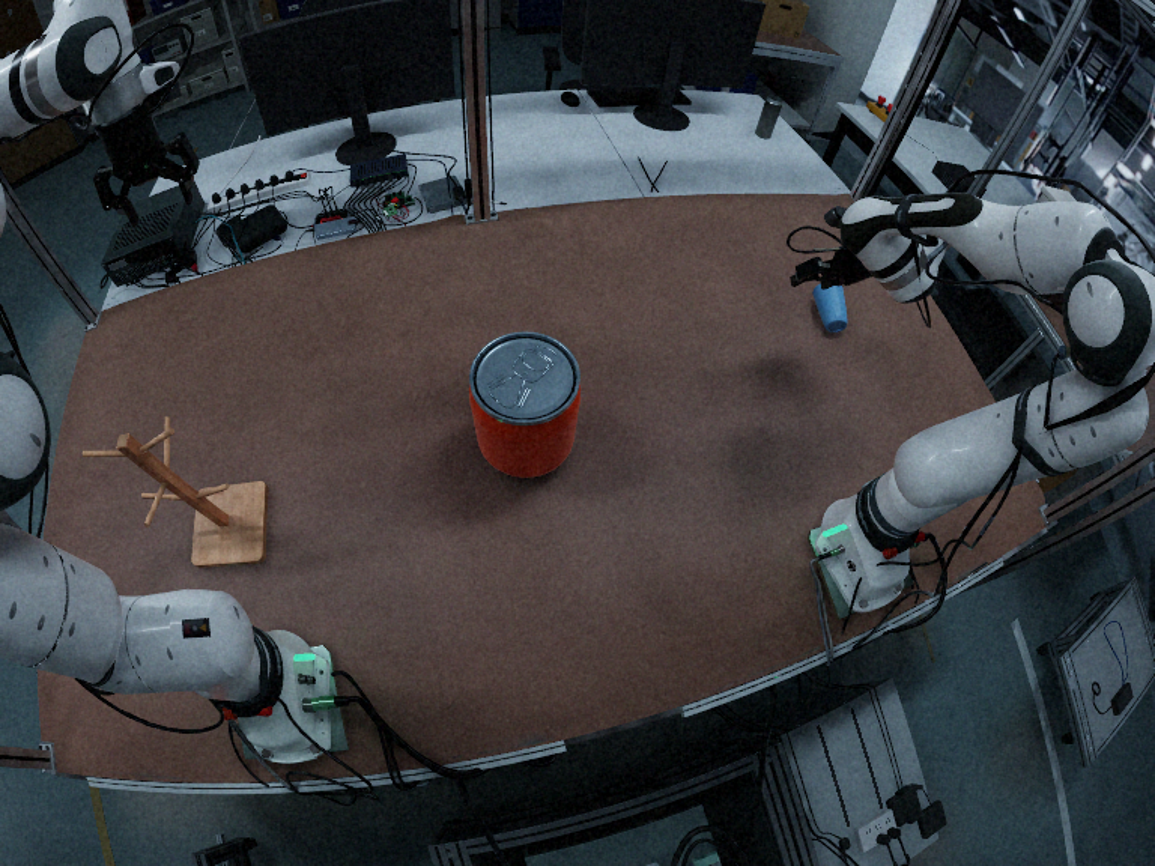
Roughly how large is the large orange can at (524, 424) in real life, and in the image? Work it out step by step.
Physical span ≈ 24.2 cm
Edges: (524, 332), (524, 477)
Span in the image = 477 − 332 = 145 px
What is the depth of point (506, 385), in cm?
79.2
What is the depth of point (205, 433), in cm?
92.7
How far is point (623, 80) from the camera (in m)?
1.47
